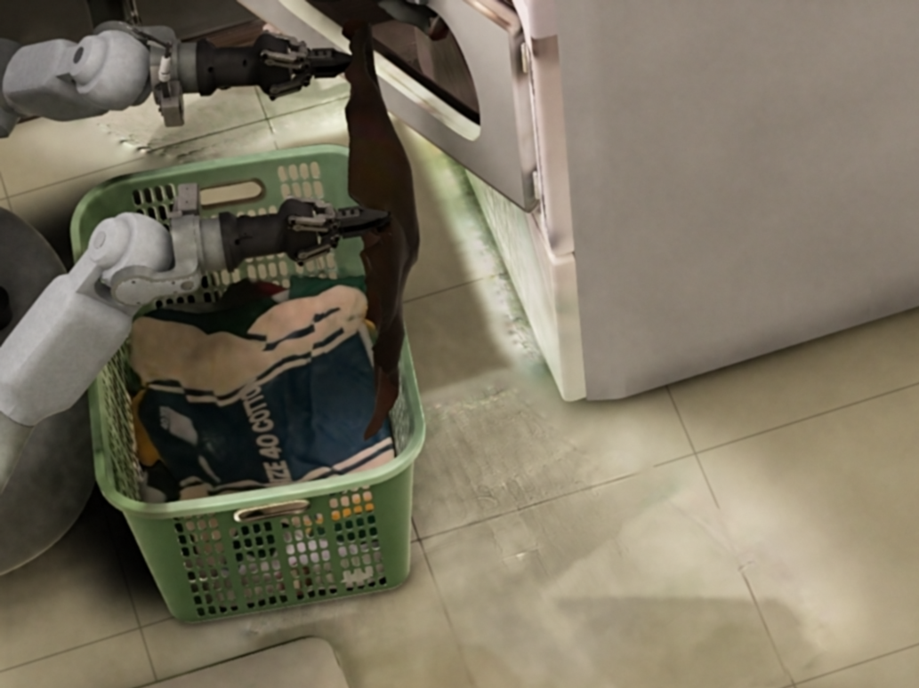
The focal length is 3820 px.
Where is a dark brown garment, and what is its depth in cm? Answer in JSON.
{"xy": [392, 246], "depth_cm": 448.2}
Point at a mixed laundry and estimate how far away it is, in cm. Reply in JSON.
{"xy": [233, 292], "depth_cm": 515.6}
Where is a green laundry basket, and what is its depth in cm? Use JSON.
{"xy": [157, 539], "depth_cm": 476.6}
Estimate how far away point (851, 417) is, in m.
5.112
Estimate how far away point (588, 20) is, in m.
4.512
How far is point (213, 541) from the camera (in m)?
4.783
